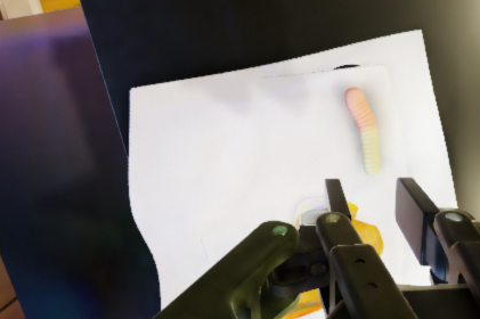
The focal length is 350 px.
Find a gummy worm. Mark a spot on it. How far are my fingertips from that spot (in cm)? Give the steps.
Where the fingertips would meet: pixel (368, 198), depth ≈ 16.6 cm
Gummy worm: pixel (366, 131), depth ≈ 20.8 cm
Forward = object depth − fingertip depth = 20.8 − 16.6 = 4.2 cm
Right of the fingertips ≈ 0.8 cm
Down from the fingertips ≈ -3.2 cm
Straight-line distance = √(forward² + right² + down²) = √(4.2² + 0.8² + (-3.2)²) = 5.3 cm
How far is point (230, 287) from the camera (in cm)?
8.8
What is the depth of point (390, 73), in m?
0.210
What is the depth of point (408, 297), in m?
0.087
